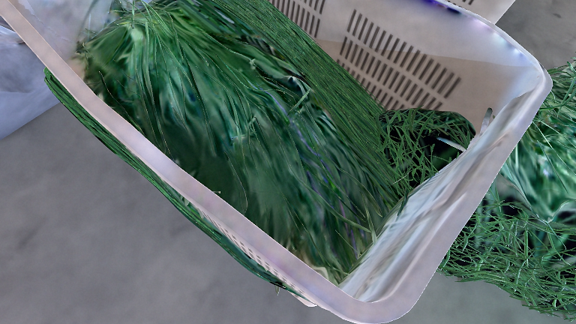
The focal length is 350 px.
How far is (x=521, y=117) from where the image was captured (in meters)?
0.435

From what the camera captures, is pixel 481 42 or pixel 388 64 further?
pixel 388 64

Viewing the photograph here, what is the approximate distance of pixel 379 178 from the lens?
2.179 feet

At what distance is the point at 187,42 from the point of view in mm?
638

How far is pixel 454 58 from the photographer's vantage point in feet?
1.863

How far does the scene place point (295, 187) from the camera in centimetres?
59.4

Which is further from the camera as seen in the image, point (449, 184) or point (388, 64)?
point (388, 64)

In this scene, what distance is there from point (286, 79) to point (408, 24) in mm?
225

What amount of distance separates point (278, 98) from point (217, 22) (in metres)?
0.201

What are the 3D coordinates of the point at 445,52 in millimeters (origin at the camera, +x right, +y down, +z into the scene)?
(254, -176, 572)

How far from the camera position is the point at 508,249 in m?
0.627

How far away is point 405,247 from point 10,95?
0.738 metres

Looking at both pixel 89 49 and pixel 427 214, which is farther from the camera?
pixel 89 49

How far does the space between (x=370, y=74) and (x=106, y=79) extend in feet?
1.598

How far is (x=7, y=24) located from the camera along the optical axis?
2.475ft

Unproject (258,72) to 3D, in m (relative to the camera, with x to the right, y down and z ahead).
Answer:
(-0.054, -0.164, 0.648)

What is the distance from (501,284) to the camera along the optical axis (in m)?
0.703

